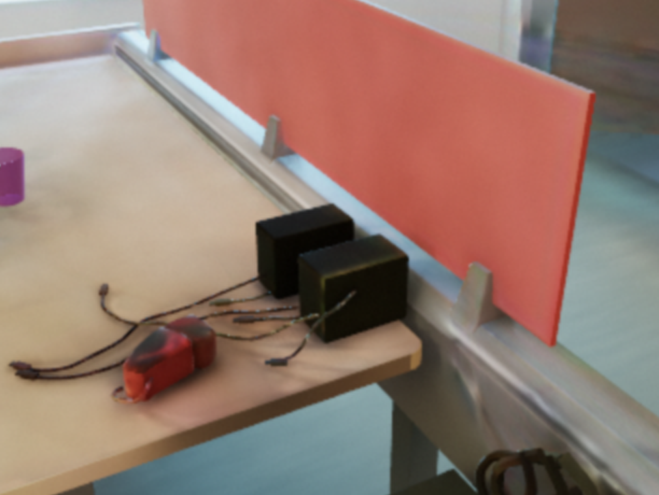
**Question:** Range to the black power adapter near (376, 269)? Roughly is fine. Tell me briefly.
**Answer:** Somewhere near 1.1 m.

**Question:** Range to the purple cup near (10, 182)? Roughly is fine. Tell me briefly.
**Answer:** Somewhere near 1.5 m.

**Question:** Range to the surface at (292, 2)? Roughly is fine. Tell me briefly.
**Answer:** Somewhere near 1.4 m.

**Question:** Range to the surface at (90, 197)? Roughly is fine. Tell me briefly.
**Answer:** Somewhere near 1.5 m.

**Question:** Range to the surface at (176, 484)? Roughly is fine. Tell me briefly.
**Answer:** Somewhere near 2.0 m.

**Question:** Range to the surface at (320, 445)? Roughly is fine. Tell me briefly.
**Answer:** Somewhere near 2.1 m.

